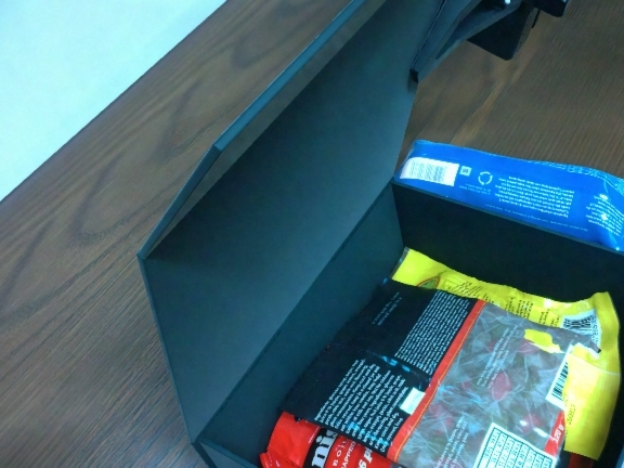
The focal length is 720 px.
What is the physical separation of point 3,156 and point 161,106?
16.3cm

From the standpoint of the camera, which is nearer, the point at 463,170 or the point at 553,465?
the point at 553,465

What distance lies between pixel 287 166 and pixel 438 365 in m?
0.174

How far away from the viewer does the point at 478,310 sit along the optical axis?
40.6cm

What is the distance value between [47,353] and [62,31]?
353mm

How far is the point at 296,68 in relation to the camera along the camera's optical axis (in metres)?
0.146

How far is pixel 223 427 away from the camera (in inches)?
14.53

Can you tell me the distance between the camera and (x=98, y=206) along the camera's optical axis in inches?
23.92

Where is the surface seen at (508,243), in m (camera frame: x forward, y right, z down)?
(0.421, 0.117, 0.005)

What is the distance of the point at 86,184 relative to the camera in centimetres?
63.0

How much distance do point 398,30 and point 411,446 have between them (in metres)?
0.199

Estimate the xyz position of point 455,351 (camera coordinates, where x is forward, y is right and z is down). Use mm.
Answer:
(392, 79, 65)

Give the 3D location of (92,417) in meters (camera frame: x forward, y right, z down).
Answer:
(0.470, -0.141, 0.118)

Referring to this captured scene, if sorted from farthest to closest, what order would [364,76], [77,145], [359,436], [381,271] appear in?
[77,145], [381,271], [359,436], [364,76]

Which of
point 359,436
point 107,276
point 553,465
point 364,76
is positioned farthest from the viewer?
point 107,276

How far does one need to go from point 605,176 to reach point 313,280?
0.690ft

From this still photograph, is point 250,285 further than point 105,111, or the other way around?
point 105,111

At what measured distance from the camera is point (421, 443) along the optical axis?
0.357 meters

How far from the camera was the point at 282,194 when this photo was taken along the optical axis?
27.7 cm

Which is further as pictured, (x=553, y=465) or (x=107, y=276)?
(x=107, y=276)

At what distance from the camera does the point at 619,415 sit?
39.5 centimetres

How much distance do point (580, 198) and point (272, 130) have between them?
0.294 metres

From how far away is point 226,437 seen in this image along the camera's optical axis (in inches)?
14.73
